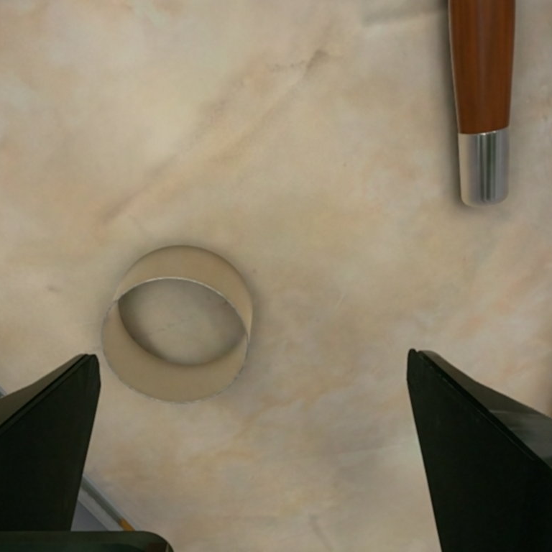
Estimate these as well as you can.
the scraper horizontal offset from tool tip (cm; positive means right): 9
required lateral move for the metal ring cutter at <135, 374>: left
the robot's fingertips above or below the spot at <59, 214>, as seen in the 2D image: below
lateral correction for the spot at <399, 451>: right
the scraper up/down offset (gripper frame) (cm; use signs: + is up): 11
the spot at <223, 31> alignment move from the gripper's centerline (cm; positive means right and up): -1, 13
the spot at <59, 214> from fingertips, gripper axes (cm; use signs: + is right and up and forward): -9, 5, 9
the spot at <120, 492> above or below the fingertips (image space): below
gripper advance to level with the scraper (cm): 6
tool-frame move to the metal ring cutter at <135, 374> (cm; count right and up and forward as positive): -6, -3, 9
